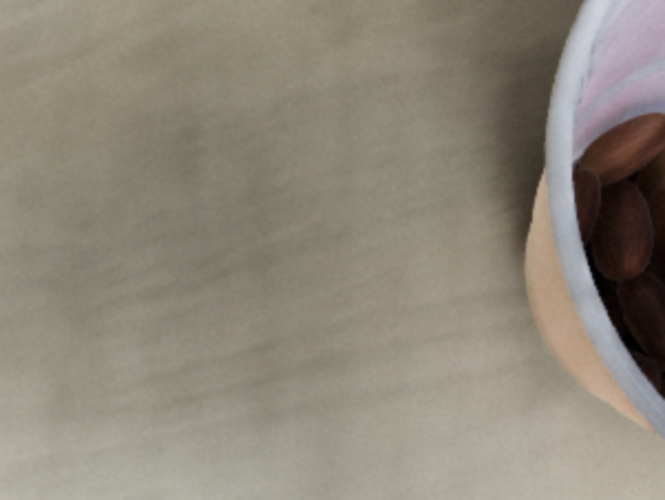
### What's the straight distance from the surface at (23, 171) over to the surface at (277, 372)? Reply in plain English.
The real-world distance between the surface at (23, 171) and the surface at (277, 372) is approximately 66 mm.

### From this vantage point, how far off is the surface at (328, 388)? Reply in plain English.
Relative to the camera, the surface at (328, 388) sits at a depth of 326 mm.

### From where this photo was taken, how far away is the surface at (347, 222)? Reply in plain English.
The range from the camera to the surface at (347, 222) is 330 mm.

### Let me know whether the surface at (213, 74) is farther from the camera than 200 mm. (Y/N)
Y.

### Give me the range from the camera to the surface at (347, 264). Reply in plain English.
The surface at (347, 264) is at a depth of 329 mm.

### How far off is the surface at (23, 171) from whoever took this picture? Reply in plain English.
Along the camera's viewing axis, the surface at (23, 171) is 328 mm out.

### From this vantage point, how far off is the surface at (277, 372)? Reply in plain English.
Measured from the camera, the surface at (277, 372) is 326 mm away.

